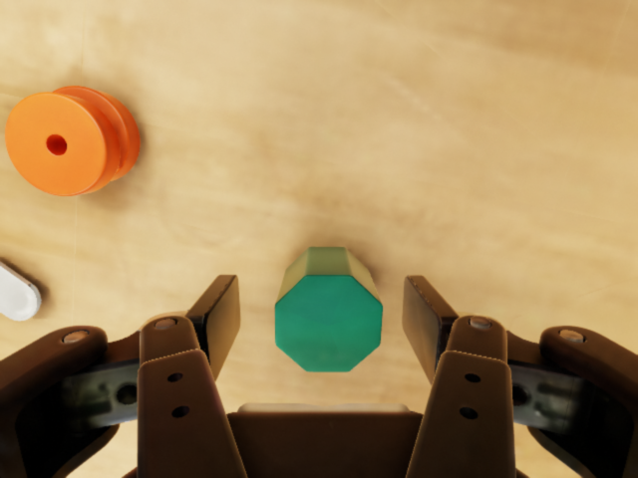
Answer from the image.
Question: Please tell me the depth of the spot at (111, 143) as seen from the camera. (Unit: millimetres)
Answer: 129

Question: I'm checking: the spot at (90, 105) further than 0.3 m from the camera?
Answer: No

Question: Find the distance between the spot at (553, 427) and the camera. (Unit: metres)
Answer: 0.079

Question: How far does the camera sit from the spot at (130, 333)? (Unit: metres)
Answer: 0.167

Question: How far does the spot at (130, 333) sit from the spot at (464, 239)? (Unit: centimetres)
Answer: 16.0

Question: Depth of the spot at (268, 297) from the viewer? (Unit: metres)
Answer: 0.162

